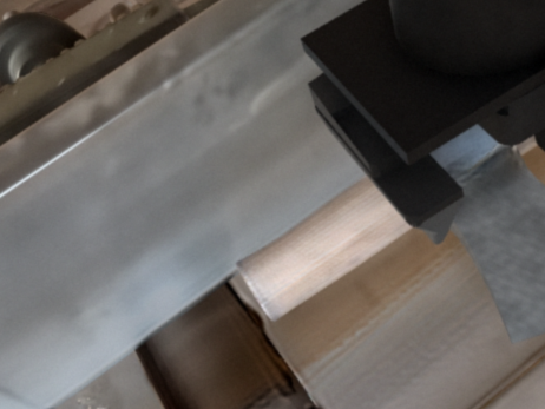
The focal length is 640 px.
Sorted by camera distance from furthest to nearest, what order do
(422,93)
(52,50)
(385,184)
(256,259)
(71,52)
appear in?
1. (52,50)
2. (71,52)
3. (256,259)
4. (385,184)
5. (422,93)

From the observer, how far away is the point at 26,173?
22.9 centimetres

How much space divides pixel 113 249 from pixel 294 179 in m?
0.09

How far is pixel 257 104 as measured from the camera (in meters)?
0.26

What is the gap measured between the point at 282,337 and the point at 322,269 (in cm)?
4.3

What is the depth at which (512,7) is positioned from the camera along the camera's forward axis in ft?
0.54

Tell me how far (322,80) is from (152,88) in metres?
0.06

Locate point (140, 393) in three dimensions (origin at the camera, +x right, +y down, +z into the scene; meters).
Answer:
(-0.063, 0.091, 0.308)

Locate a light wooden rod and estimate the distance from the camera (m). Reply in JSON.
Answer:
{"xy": [270, 270], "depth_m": 0.285}

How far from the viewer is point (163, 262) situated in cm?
28.4

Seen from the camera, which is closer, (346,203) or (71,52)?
(346,203)

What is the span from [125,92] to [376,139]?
0.09 metres

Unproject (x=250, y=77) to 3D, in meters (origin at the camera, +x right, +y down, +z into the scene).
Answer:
(-0.008, -0.049, 0.249)

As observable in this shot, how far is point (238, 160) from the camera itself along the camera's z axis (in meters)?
0.27

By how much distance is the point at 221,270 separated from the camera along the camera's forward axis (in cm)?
30.6

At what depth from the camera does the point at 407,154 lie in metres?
0.18

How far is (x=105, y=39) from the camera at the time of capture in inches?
20.52

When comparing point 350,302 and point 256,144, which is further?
point 350,302
